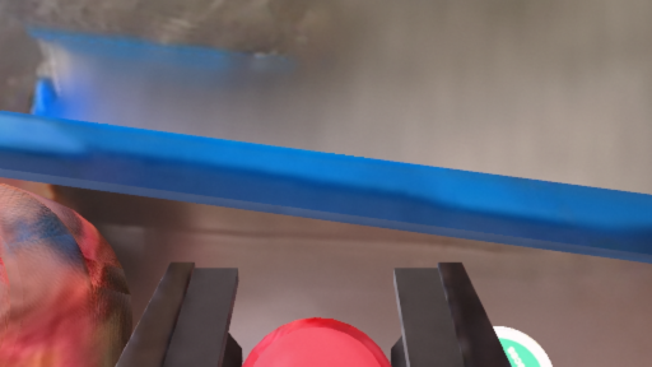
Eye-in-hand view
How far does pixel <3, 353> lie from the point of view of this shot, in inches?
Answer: Approximately 12.7 in.
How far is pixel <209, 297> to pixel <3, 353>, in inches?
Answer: Approximately 9.3 in.
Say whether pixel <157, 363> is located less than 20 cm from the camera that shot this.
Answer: Yes.
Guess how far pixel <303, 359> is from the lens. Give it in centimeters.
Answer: Approximately 13.4 cm.
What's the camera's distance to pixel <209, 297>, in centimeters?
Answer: Approximately 12.4 cm.
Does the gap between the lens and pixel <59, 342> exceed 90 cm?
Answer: No.
